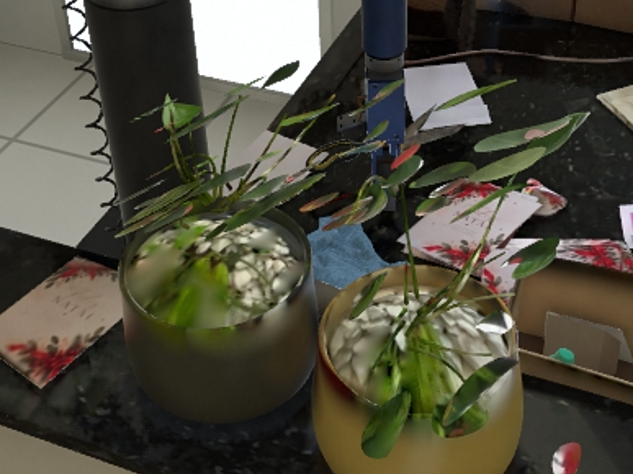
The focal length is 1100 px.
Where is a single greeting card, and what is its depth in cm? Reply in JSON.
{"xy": [46, 332], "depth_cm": 106.9}
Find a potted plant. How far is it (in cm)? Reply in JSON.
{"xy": [210, 342], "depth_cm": 89.8}
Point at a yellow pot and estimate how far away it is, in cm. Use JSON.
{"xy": [396, 335], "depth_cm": 88.8}
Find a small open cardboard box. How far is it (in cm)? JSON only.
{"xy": [599, 296], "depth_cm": 109.2}
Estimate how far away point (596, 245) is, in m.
1.231
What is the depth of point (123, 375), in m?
1.024
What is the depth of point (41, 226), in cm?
268.6
